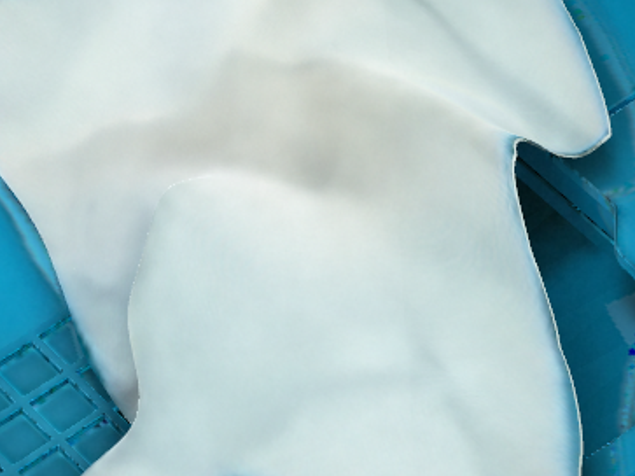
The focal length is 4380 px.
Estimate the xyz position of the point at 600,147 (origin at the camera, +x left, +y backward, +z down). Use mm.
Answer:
(-39, -598, -12)

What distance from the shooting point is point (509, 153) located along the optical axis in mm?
576

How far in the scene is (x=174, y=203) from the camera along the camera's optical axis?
22.06 inches

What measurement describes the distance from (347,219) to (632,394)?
4.6 centimetres

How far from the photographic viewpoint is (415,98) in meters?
0.58

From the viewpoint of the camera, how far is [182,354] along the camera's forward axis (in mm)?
558

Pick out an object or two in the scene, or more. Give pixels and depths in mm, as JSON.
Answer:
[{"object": "white cloth", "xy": [382, 294], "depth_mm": 567}]

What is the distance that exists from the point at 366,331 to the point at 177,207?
2.9cm

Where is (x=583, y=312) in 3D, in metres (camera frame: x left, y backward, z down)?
(-0.036, -0.594, 0.010)

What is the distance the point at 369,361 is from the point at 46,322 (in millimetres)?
53

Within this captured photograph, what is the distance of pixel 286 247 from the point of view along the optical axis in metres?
0.56

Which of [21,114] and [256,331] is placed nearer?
[256,331]

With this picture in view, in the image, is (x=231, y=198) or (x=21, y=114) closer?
(x=231, y=198)

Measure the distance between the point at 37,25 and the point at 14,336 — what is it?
0.05 metres

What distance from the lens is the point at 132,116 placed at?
595mm

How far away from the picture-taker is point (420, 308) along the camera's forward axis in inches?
22.37

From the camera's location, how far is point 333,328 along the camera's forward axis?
56.2 centimetres
